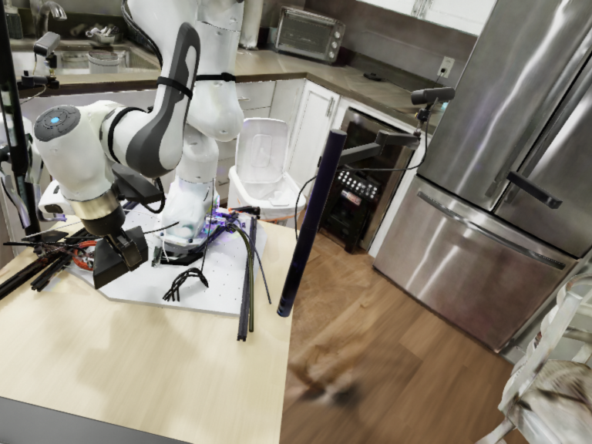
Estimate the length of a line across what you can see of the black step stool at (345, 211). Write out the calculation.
Physical size ≈ 48.5 cm
Edge pixels: (334, 238), (363, 172)
Apparent size = √((363 − 334)² + (238 − 172)²) = 72 px
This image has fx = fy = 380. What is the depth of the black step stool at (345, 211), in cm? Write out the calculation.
Distance from the camera = focal length × physical size ÷ apparent size = 380 × 48.5 ÷ 72 = 256.0 cm
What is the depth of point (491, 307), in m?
1.952
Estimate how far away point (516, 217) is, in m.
1.745
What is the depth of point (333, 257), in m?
2.417
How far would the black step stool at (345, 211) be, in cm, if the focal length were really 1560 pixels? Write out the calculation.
Distance from the camera = focal length × physical size ÷ apparent size = 1560 × 48.5 ÷ 72 = 1050.8 cm
